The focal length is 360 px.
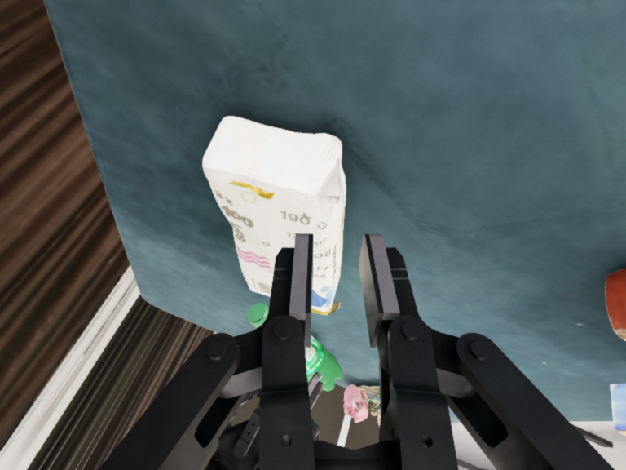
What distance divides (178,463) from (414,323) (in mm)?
73

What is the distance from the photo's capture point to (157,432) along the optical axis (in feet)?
0.284

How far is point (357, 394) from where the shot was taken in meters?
0.748

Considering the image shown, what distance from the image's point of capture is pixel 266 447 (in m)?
0.080

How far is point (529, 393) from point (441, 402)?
0.084 feet

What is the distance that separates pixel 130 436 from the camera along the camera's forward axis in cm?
8.6

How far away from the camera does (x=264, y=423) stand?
0.083 m

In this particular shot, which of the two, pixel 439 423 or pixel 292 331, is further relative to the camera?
pixel 292 331

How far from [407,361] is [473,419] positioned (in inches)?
1.19

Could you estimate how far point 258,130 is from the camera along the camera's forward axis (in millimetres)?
242

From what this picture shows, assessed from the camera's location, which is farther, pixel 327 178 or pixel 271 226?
pixel 271 226

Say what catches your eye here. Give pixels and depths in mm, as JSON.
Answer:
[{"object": "pink flowers", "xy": [354, 406], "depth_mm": 704}]

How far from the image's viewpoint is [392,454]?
8.5 centimetres

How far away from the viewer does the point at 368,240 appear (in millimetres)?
133

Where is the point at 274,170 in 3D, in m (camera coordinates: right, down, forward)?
(-0.024, -0.040, 0.225)

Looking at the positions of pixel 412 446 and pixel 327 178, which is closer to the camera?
pixel 412 446

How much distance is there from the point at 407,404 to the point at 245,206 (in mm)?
178

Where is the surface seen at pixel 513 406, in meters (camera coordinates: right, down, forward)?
(0.051, 0.043, 0.091)
